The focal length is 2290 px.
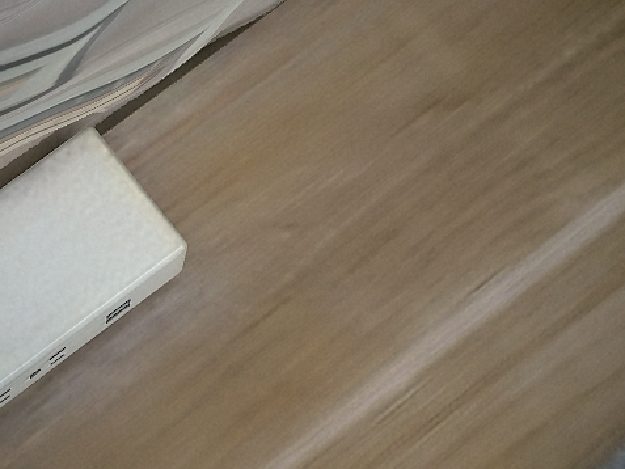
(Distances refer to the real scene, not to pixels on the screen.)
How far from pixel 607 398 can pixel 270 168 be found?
0.188m

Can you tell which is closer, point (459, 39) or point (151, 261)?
point (151, 261)

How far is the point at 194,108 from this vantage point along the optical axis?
1062 mm

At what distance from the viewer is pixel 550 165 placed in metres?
1.078

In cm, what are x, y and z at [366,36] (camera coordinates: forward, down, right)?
(108.1, -9.4, 2.5)

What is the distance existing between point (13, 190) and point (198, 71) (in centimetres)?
12.0

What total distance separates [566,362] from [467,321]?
0.163 ft

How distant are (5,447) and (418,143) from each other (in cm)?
23.8

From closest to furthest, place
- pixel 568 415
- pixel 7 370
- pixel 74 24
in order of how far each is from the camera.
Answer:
pixel 74 24, pixel 7 370, pixel 568 415

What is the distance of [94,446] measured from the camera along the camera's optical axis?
102.0 centimetres

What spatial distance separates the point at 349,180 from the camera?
1064 millimetres

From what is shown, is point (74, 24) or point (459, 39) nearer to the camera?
point (74, 24)

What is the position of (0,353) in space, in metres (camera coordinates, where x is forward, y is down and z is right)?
(0.976, 0.051, -0.133)

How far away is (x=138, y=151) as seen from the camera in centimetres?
105.4

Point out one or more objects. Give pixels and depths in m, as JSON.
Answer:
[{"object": "white power outlet box", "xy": [4, 313], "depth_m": 0.980}]

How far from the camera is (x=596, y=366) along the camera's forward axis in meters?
1.059

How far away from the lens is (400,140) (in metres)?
1.072

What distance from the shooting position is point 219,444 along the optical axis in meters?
1.027
